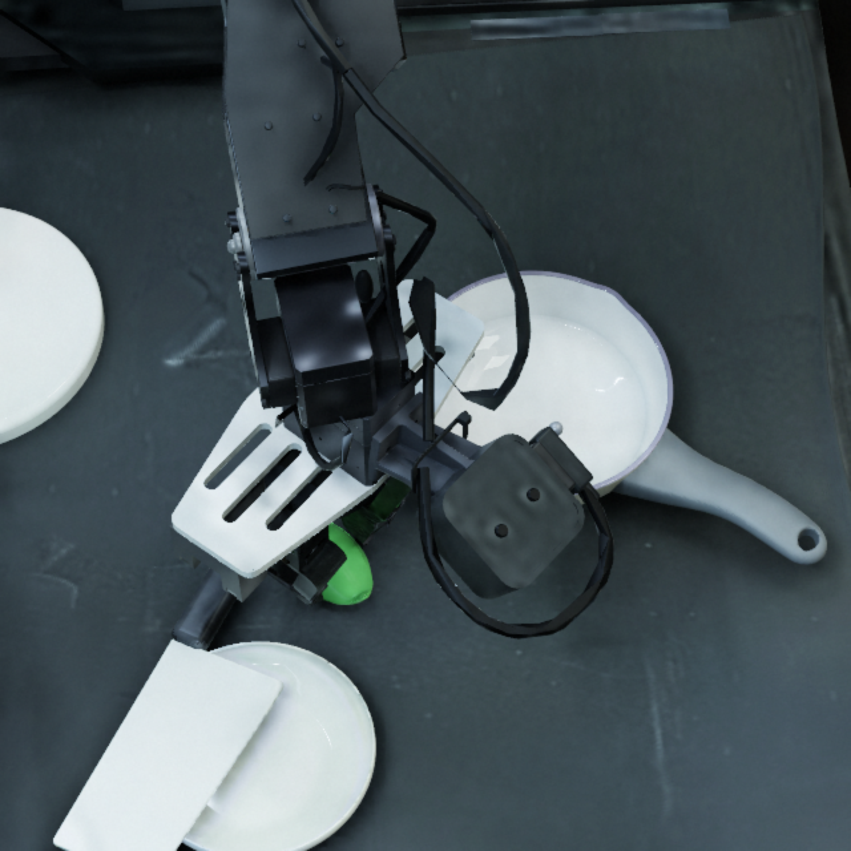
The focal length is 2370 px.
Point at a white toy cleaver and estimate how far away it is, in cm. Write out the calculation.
Location: (160, 795)
Edges: (131, 706), (232, 766)
Apparent size = √((232 - 131)² + (766 - 706)²) = 117 px
Physical size ≈ 5.1 cm
Distance from the camera = focal length × physical size / apparent size = 2370 × 5.1 / 117 = 103.3 cm
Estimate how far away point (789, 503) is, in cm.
102.6
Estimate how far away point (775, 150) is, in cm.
117.3
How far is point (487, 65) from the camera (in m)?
1.206
